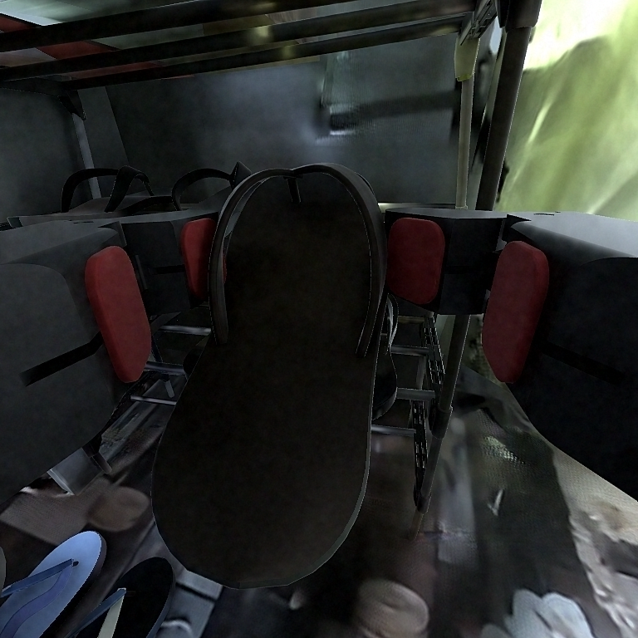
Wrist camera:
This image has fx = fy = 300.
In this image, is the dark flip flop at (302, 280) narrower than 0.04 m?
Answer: No
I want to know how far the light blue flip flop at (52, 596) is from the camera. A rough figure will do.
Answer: That's 0.39 m.
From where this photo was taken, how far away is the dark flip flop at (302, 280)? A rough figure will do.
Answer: The depth is 0.16 m.
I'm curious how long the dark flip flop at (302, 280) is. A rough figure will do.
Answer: My estimate is 0.16 m.
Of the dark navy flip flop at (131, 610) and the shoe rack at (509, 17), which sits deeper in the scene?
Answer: My answer is the dark navy flip flop.
